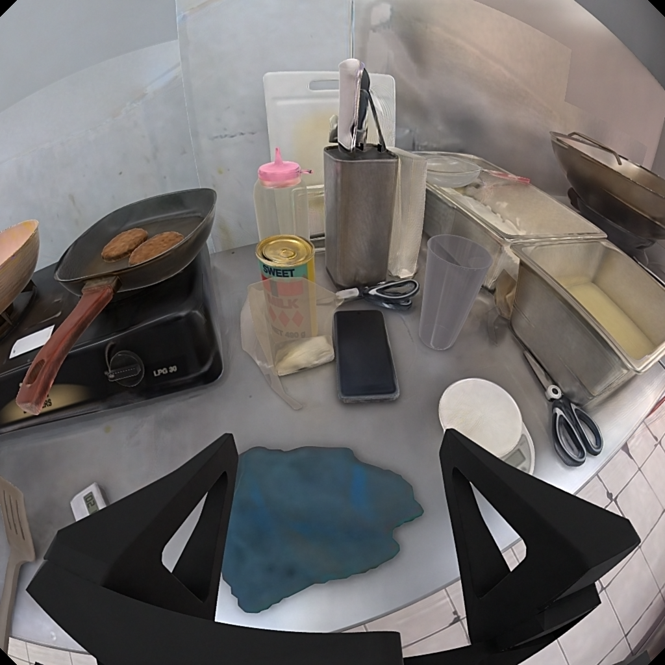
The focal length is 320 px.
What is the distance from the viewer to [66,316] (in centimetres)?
35.4

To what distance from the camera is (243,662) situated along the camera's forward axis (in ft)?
0.089

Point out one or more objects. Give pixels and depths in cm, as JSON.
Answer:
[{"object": "scissors", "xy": [563, 406], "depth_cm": 35.0}, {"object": "large steel wok", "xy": [636, 212], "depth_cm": 45.9}, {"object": "steel tray", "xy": [616, 335], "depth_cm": 39.0}, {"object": "black phone", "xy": [354, 351], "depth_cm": 43.0}, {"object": "clear plastic cup", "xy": [451, 304], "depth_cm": 37.7}, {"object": "dark frying pan", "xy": [87, 274], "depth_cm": 37.0}]

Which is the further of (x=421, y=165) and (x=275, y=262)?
(x=421, y=165)

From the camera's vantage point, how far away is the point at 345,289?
0.538m

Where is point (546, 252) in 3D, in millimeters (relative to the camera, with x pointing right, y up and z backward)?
(344, 129, -416)

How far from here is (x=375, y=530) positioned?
0.260m

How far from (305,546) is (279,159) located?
0.477 m

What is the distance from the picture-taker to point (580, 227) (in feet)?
1.674

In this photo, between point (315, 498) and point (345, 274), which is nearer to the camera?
point (315, 498)

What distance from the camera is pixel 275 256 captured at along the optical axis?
14.28 inches

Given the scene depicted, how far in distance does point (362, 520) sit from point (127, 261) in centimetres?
44.6

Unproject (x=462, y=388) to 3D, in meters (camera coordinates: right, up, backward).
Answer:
(0.159, -0.068, -0.359)

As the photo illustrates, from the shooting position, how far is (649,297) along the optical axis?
0.373 m

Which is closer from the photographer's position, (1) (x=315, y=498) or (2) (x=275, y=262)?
(1) (x=315, y=498)

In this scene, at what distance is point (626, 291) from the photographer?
42.3cm

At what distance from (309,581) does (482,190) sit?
3.236ft

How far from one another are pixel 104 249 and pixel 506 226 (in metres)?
0.905
